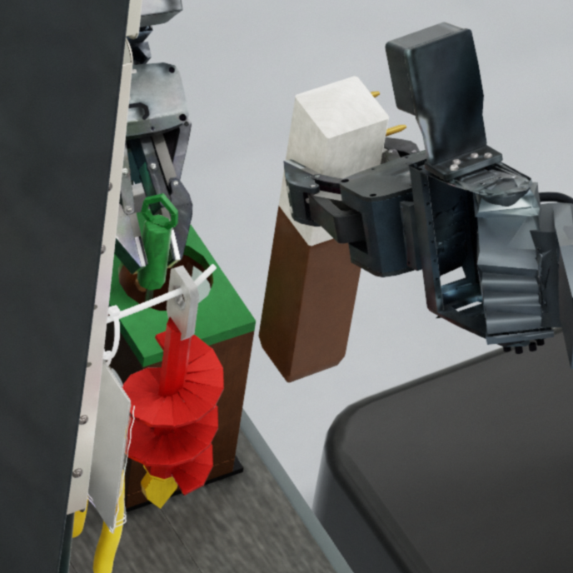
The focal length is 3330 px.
Prompt: Where along the depth axis is the spot at pixel (x=188, y=262), counting from the camera (feet)? Answer in a sentence.
Response: It's 7.7 ft away.

Prompt: please estimate depth for the spot at pixel (x=44, y=299)
Report lengths in feet. Tell me briefly.
Response: Depth: 5.8 ft.

Prompt: Which of these two is further from the camera: the spot at pixel (x=172, y=470), the spot at pixel (x=96, y=33)? Answer in a sentence.
Response: The spot at pixel (x=172, y=470) sits farther back.

Prompt: distance from the spot at pixel (x=371, y=490) to the spot at pixel (x=188, y=262) (feet)? Tell me briefly.
Response: Around 2.6 ft, point to point.

